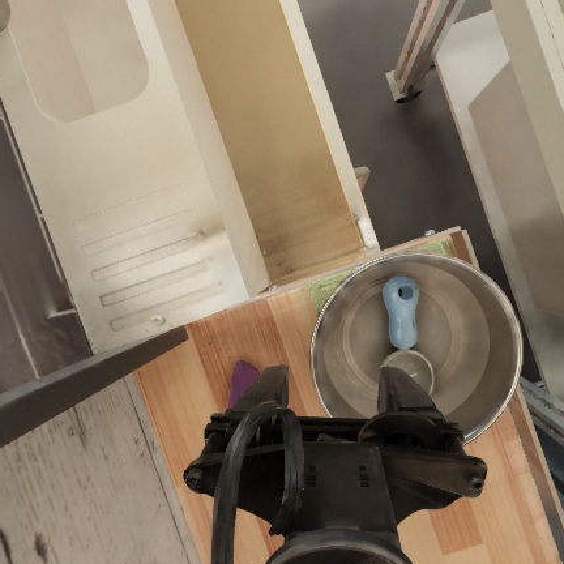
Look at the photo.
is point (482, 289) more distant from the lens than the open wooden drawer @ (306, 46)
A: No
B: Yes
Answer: A
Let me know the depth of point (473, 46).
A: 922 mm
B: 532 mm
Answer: B
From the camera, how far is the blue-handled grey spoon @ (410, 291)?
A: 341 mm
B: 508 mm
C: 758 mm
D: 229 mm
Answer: D
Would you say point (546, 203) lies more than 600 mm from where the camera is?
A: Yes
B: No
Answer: B
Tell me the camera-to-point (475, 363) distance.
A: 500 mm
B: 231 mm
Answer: B
